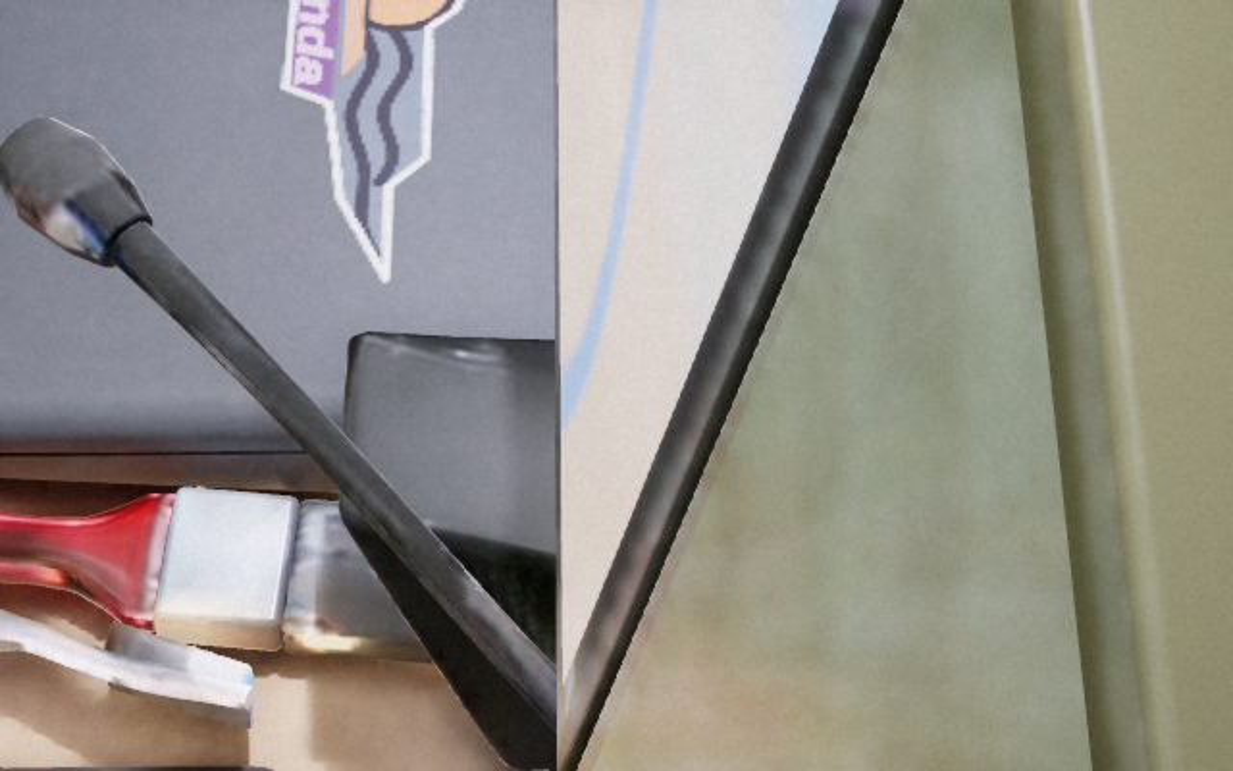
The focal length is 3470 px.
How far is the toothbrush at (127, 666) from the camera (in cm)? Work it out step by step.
Actual size ≈ 1.5 cm
Opposite edges: (120, 691), (138, 628)
Size in pixels = √((138 − 120)² + (691 − 628)²) = 66 px
Distance = focal length × actual size / size in pixels = 3470 × 1.5 / 66 = 78.9 cm
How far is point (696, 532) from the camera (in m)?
0.544
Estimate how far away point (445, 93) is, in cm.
84.0
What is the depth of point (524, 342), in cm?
76.5
